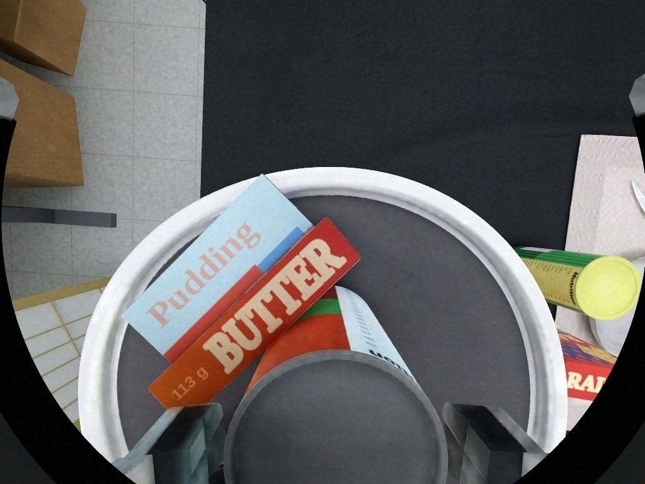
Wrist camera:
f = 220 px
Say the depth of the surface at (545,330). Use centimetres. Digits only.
13.2

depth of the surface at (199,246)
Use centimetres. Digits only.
8.8

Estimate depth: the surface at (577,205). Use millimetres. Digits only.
304

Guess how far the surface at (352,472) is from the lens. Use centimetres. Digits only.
6.4

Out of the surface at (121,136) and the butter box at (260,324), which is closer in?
butter box at (260,324)

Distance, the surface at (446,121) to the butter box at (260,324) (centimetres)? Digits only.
34.9

